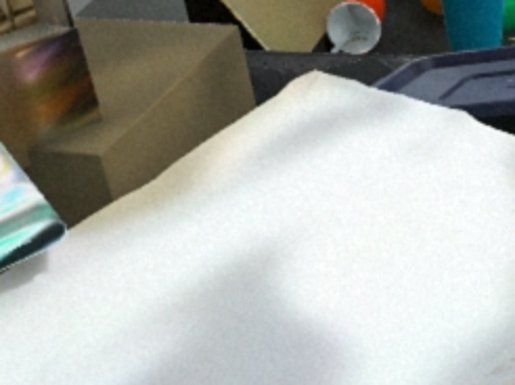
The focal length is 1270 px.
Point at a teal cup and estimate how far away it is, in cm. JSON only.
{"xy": [476, 19], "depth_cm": 160.7}
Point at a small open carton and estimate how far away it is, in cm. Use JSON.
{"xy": [7, 65], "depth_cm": 107.1}
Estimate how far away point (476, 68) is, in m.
1.455
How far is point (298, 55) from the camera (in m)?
1.590
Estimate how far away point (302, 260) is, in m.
0.969
